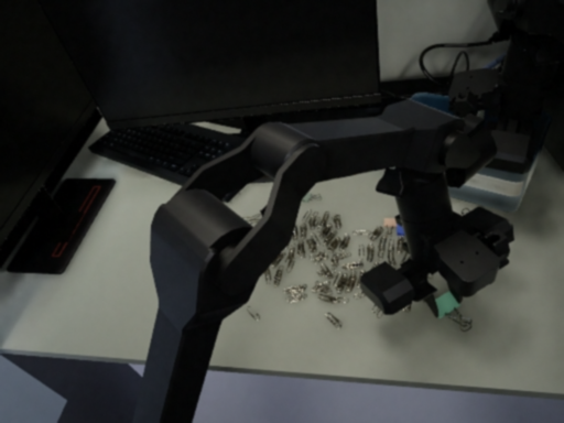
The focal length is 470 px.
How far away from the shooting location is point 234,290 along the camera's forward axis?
309 mm

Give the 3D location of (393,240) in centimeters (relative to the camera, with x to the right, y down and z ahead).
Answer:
(16.9, 4.4, 70.2)

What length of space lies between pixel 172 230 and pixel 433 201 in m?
0.29

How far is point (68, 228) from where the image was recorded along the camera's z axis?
0.87 metres

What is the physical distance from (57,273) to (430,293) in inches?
24.49

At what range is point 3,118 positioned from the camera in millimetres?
724

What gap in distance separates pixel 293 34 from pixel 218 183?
390mm

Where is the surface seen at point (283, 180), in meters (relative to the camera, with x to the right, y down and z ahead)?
(0.001, -0.021, 0.314)

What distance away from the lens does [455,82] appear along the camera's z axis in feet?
2.03

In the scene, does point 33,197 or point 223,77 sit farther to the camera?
point 33,197

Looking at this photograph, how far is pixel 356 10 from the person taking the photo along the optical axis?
63.3 cm

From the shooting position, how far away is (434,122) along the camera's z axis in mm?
420

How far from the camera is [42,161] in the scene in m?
0.81

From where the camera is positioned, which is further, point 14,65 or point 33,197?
point 33,197

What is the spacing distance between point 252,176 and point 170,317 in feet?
0.40

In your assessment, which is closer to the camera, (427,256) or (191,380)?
(191,380)

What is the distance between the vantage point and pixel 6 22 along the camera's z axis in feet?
2.36
